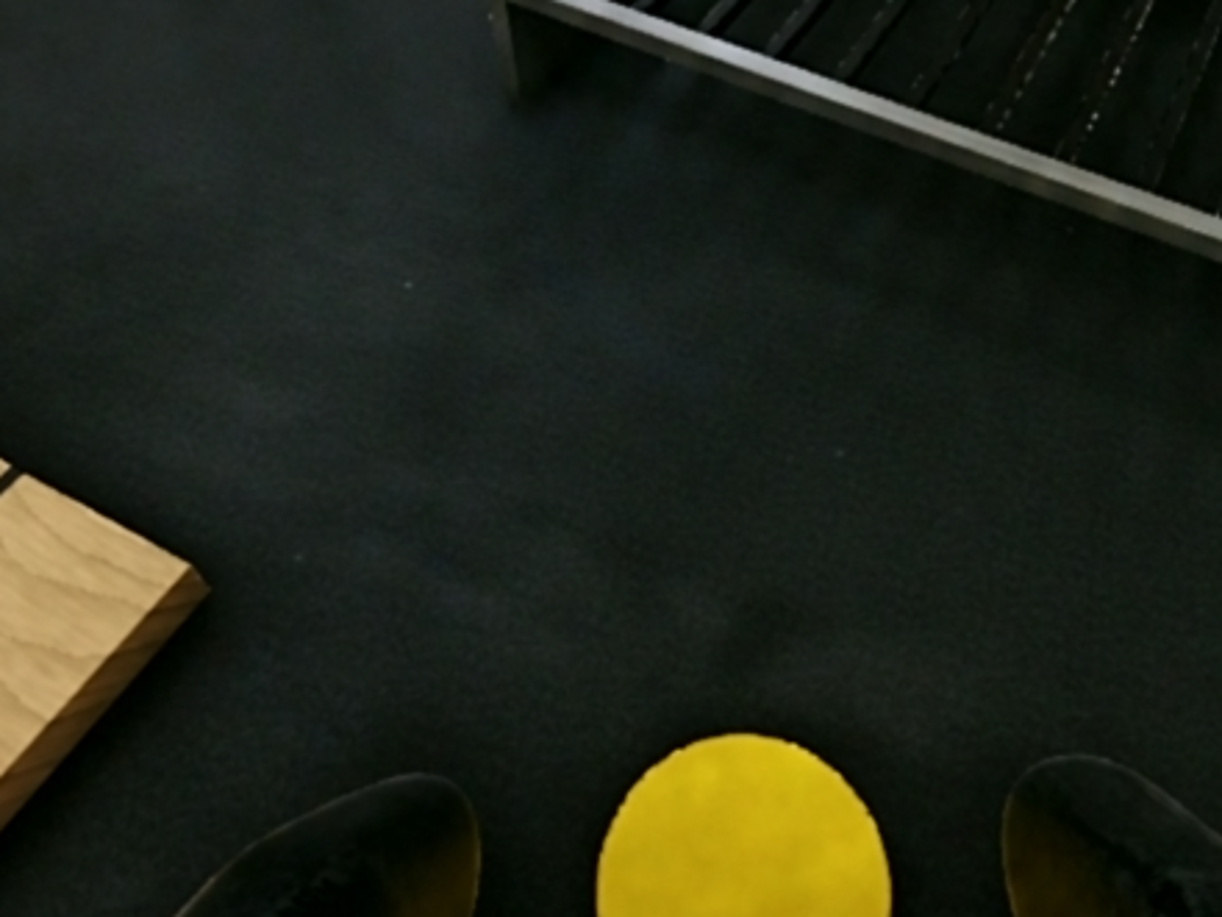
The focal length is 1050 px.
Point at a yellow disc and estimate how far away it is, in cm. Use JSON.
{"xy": [695, 862], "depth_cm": 10.8}
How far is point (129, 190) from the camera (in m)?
0.17
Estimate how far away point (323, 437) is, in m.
0.14
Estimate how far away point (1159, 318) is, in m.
0.16
